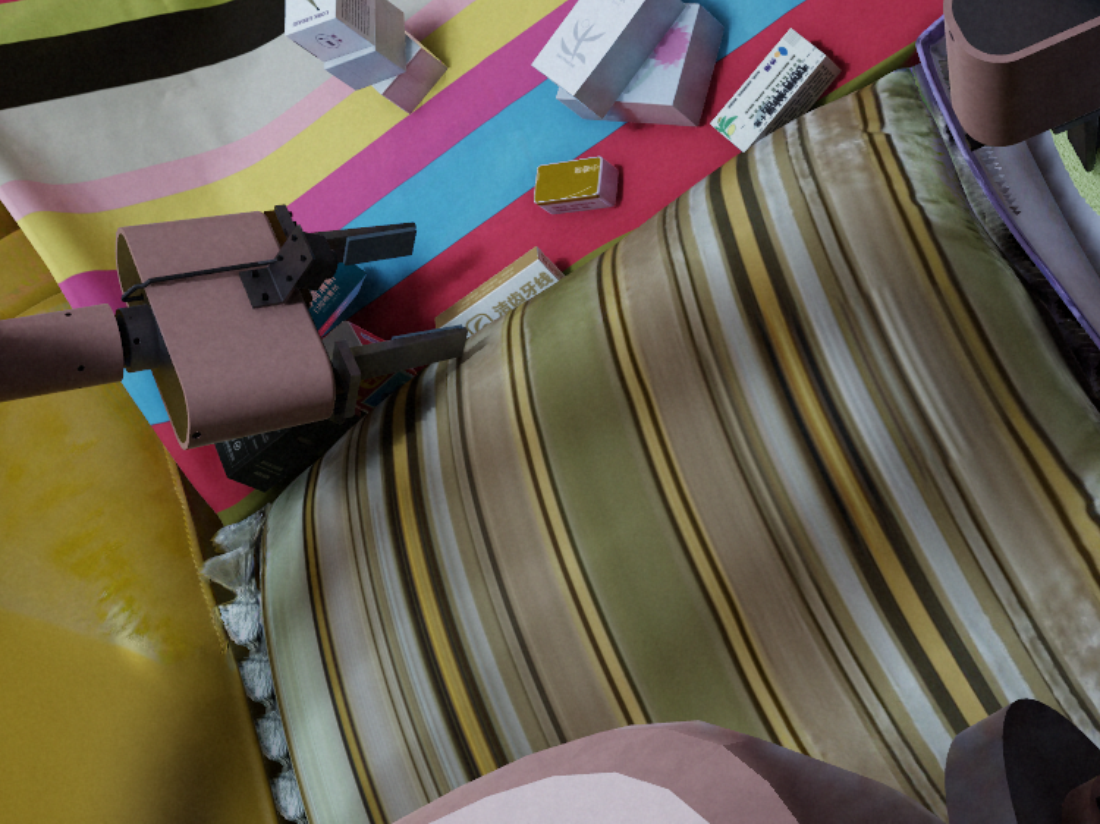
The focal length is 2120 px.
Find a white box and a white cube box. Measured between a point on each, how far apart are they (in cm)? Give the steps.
White box: at (607, 59), depth ≈ 123.2 cm
White cube box: at (385, 59), depth ≈ 132.8 cm
Gap in the image plane ≈ 14.4 cm
Depth gap = 132.8 − 123.2 = 9.6 cm
Distance = √(gap in the image plane² + depth gap²) = √(14.4² + 9.6²) = 17.3 cm
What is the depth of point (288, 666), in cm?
123.8
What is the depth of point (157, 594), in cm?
132.1
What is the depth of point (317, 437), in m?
1.311
